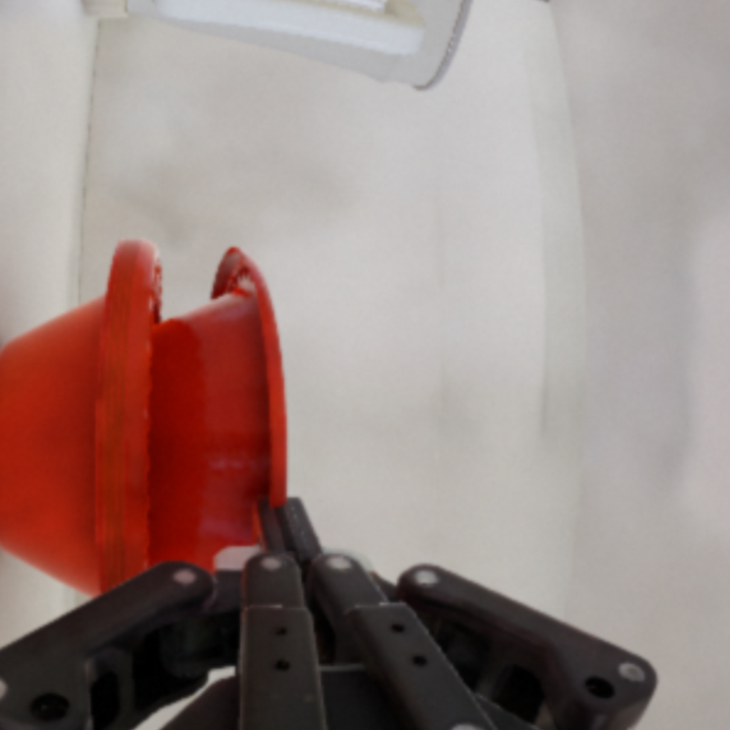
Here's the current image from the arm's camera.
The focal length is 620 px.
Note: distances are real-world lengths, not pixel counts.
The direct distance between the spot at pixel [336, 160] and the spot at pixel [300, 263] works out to 3.3 inches.
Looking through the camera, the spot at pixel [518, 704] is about 4.5 inches away.
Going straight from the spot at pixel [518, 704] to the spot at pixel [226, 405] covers 4.4 inches.
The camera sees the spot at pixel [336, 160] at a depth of 17.5 inches.
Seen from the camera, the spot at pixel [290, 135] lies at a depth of 17.1 inches.
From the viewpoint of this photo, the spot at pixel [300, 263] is 16.9 inches away.
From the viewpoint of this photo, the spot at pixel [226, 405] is 6.9 inches away.
